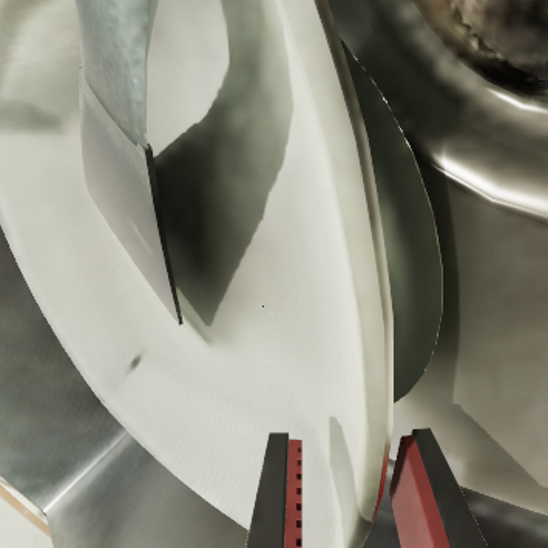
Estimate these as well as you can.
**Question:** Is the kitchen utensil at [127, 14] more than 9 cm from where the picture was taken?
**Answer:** no

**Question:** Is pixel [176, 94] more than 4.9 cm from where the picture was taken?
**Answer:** yes

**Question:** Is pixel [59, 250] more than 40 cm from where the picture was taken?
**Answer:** no

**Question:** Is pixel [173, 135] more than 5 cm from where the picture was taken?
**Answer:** yes

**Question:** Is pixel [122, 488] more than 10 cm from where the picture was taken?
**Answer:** yes

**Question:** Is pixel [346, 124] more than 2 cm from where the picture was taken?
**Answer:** yes

